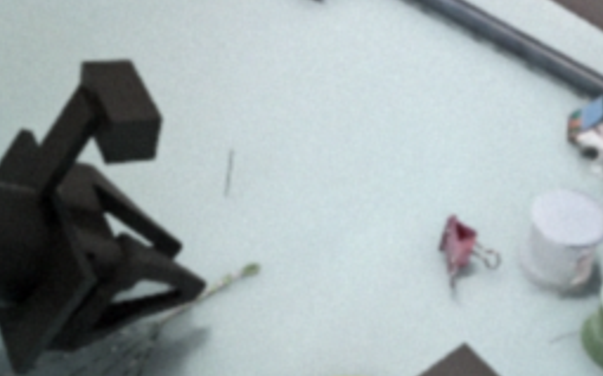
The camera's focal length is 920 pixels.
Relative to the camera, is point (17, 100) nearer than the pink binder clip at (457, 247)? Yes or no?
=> No
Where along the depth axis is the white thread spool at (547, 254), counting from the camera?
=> It's 552 millimeters away.
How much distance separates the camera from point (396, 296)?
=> Somewhere near 561 millimeters.
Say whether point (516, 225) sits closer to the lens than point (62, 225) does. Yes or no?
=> No
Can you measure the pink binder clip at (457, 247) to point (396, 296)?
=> About 48 millimeters apart.
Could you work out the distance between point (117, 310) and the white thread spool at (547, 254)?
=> Somewhere around 253 millimeters.
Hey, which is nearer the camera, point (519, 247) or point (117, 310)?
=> That would be point (117, 310).
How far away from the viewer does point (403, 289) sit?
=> Estimated at 565 millimeters.
